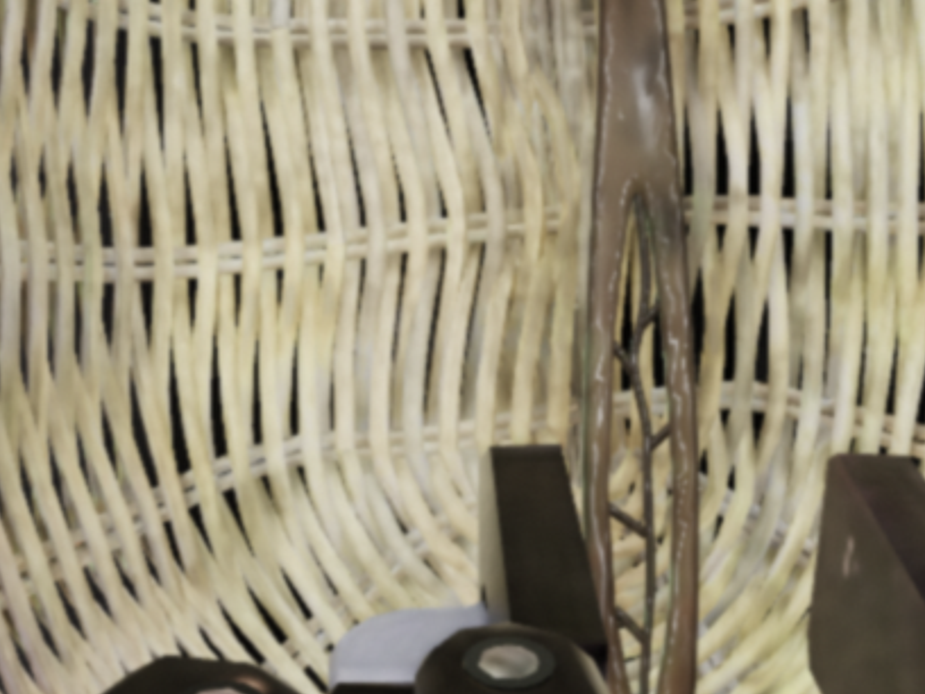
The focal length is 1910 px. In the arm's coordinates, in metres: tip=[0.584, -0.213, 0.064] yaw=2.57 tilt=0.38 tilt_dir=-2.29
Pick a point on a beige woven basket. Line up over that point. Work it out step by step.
Beige woven basket: at (368, 62)
Where the gripper would land: (609, 525)
Gap right in the picture ≈ -0.025 m
Gap up in the picture ≈ 0.053 m
Picture right, in the arm's axes = (cos(yaw), sin(yaw)) = (cos(2.57), sin(2.57)) = (-0.841, 0.541)
Picture up, in the arm's axes = (-sin(yaw), cos(yaw)) = (-0.541, -0.841)
Move = gap right × picture right + gap up × picture up = -0.025 × (-0.841, 0.541) + 0.053 × (-0.541, -0.841) = (-0.008, -0.058) m
New position = tip + move = (0.584, -0.213) + (-0.008, -0.058) = (0.576, -0.271) m
Distance to move = √((-0.008)² + (-0.058)²) = 0.059 m
Lined up before the move (within 0.02 m)? 0.059 ≥ 0.02, so no
